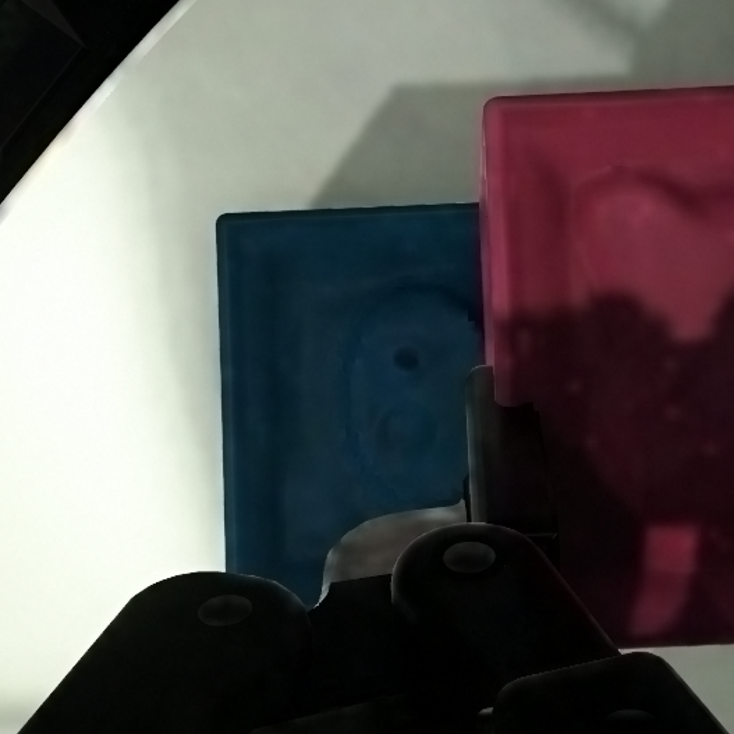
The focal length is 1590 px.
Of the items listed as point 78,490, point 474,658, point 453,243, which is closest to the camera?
point 474,658

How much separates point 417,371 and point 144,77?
0.09m

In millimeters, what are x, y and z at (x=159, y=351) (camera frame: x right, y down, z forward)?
(-35, -3, 268)

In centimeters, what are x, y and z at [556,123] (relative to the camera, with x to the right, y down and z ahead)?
(1.9, -2.4, 15.5)

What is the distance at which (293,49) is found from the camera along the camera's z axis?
0.888 feet

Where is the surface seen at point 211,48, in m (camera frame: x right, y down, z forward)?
(-0.027, -0.055, 0.271)

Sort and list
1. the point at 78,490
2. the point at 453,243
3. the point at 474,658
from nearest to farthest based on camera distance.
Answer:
the point at 474,658 → the point at 453,243 → the point at 78,490

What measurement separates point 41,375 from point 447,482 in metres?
0.09

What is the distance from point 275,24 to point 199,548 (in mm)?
90

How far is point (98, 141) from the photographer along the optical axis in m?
0.27

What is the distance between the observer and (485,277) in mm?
204

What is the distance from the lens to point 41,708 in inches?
4.27

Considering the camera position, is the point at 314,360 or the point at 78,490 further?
the point at 78,490

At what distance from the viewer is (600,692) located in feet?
0.32

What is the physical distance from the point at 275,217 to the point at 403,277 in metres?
0.02

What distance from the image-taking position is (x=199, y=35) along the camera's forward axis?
27.2 centimetres

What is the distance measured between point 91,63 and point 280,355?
2.485 ft

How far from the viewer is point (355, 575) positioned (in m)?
0.13

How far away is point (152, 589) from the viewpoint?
0.398 ft

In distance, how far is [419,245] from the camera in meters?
0.22

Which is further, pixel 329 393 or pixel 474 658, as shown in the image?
pixel 329 393

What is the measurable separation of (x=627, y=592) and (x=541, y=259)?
0.107ft
